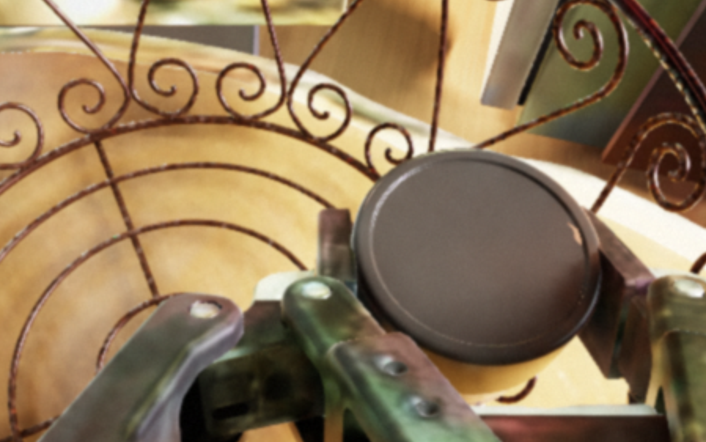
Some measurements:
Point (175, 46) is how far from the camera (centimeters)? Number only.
33.7
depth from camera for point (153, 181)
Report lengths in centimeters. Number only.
29.9
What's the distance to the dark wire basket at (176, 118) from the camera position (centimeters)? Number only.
29.9
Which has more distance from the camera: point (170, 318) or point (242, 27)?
point (242, 27)
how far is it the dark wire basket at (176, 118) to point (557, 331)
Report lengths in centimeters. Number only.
20.6
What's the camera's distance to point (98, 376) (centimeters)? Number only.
9.9
